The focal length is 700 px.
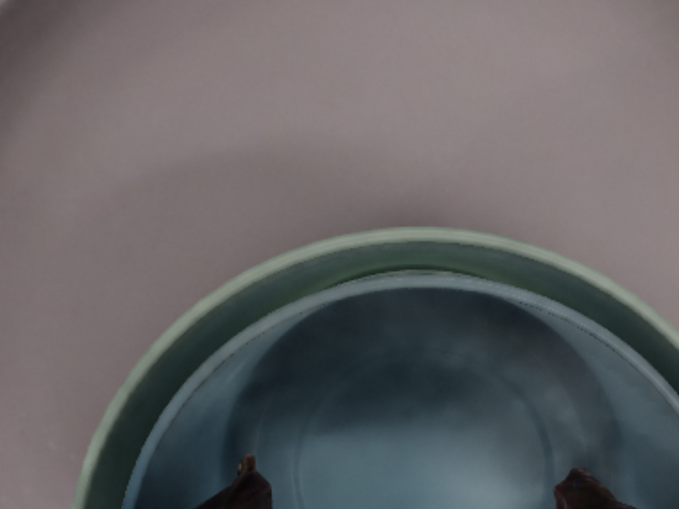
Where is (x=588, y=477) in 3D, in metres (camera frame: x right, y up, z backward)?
(0.054, -0.048, -0.146)

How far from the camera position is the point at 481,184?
196mm

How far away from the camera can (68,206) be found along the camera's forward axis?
20.4 cm

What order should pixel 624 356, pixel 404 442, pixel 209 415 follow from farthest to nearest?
pixel 404 442 → pixel 209 415 → pixel 624 356

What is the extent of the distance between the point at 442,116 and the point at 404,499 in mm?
103

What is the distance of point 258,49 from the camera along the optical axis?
199mm

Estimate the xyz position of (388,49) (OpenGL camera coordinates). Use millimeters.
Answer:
(14, 57, -196)

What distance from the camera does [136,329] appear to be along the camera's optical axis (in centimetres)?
20.5

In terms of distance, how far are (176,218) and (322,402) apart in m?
0.070

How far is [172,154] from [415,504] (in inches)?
4.56

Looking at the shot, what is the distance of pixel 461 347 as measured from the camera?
169mm

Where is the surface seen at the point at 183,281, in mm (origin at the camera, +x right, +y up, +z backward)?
(-44, -8, -203)

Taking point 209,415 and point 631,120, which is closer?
point 209,415

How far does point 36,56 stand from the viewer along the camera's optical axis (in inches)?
7.94

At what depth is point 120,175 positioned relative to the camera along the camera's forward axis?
20.3cm

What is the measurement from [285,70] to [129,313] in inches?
3.22

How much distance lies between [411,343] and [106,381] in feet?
0.306

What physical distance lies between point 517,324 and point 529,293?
0.053 meters

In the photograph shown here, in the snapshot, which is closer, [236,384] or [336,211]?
[236,384]

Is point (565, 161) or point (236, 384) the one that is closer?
point (236, 384)

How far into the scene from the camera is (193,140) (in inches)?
7.91

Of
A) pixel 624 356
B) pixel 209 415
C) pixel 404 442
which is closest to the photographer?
pixel 624 356

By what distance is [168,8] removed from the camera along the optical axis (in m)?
0.200
